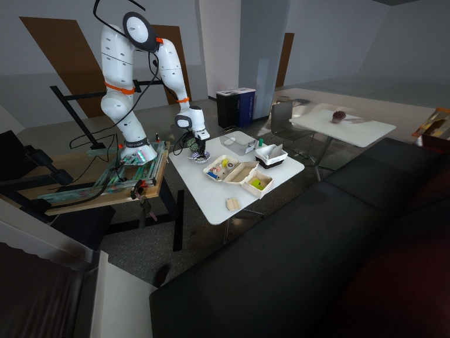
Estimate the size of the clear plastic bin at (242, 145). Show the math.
Physical span: about 35.5 cm
Opposite edges: (216, 131), (255, 148)
Apparent span = sqrt((255 - 216)^2 + (148 - 131)^2) = 43 px
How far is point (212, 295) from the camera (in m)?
0.615
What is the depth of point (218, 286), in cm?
63.8
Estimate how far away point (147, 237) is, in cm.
129.7
